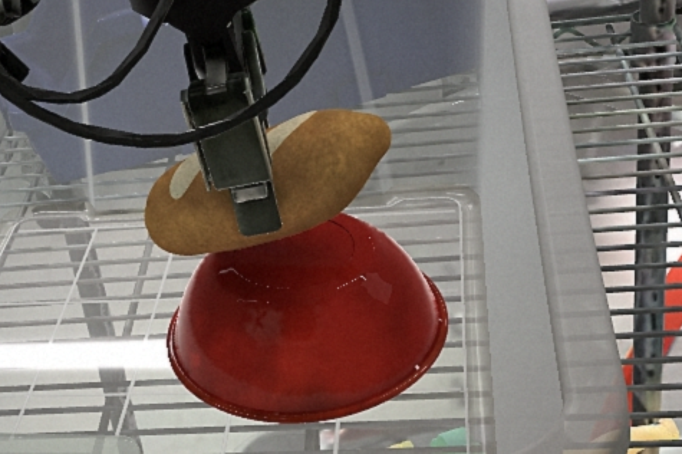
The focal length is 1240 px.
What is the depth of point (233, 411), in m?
0.651
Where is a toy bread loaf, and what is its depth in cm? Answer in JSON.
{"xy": [319, 158], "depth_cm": 62.4}
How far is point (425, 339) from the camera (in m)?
0.662
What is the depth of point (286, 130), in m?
0.640
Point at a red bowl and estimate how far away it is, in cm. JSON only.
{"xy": [286, 316], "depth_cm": 64.1}
